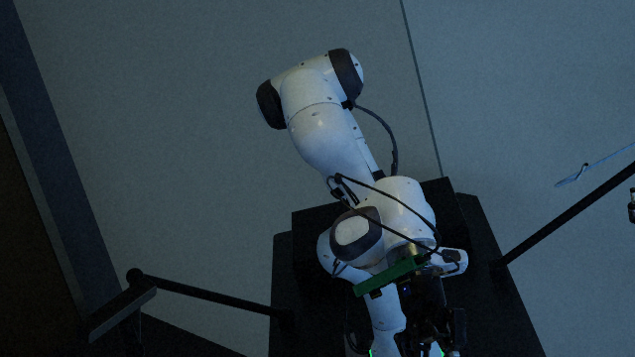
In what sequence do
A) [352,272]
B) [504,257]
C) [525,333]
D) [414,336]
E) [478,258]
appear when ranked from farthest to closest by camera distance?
[478,258] > [504,257] > [525,333] > [352,272] > [414,336]

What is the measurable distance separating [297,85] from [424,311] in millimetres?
494

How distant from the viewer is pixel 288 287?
2870 mm

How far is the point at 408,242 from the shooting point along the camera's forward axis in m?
1.71

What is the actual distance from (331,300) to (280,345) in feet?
0.72

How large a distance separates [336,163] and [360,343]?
2.380ft

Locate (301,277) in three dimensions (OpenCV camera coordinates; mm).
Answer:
(-44, 266, 2806)

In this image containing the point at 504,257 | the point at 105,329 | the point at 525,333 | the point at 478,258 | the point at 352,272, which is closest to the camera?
the point at 105,329

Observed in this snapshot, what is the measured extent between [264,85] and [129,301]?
494mm

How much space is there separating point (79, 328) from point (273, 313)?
2.715 ft

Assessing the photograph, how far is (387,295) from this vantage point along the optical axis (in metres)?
2.10

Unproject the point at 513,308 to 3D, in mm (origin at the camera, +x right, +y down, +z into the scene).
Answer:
(467, 311, 2486)

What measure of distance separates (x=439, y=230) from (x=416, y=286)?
1.09 metres

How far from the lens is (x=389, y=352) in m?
2.16

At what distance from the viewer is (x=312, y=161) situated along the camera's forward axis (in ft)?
6.21

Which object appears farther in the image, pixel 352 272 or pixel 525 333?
pixel 525 333

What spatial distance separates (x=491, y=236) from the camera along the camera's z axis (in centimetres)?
286.0

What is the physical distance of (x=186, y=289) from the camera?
2.32 meters

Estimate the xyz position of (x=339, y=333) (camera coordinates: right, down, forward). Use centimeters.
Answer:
(5.5, 38.3, 257.2)

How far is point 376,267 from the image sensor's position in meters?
1.80

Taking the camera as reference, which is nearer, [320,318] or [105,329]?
[105,329]

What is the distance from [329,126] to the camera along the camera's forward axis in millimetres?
1867

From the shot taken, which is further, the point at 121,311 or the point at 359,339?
the point at 359,339
